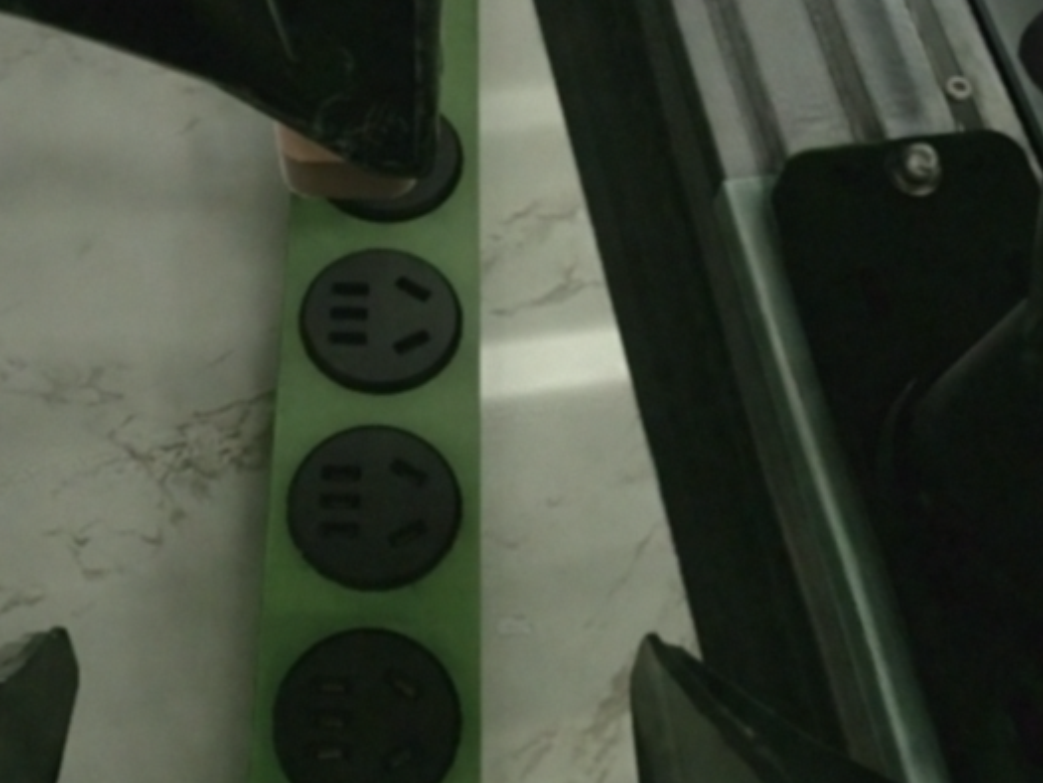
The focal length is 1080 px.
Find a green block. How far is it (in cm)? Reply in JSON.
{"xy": [352, 386], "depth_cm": 23.8}
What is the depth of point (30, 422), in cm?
26.5
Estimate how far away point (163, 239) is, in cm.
28.5
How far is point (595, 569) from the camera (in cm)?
25.6
